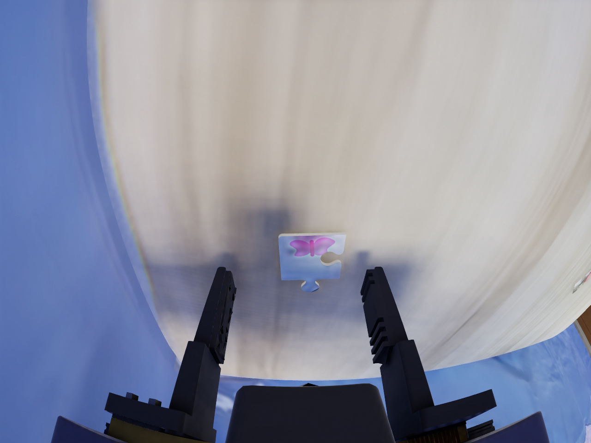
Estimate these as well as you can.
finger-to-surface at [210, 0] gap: 11.2 cm.
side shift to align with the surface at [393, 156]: Right 3.5 cm.
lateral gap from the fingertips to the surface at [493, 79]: Right 7.3 cm.
